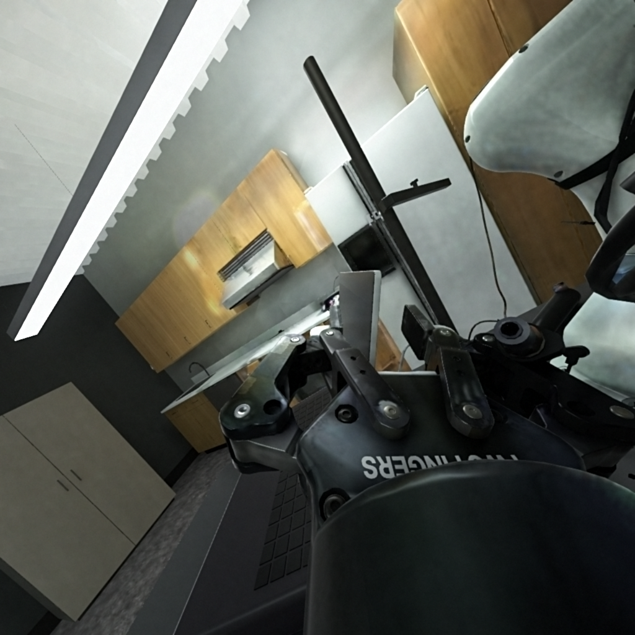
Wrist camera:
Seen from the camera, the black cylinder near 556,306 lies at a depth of 46.4 centimeters.
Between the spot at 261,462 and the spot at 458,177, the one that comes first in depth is the spot at 261,462.
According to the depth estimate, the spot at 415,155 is 129.9 centimeters from the camera.
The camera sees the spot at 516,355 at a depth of 9.6 centimeters.
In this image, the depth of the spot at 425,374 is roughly 9.7 centimeters.
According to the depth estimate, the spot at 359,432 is 7.3 centimeters from the camera.
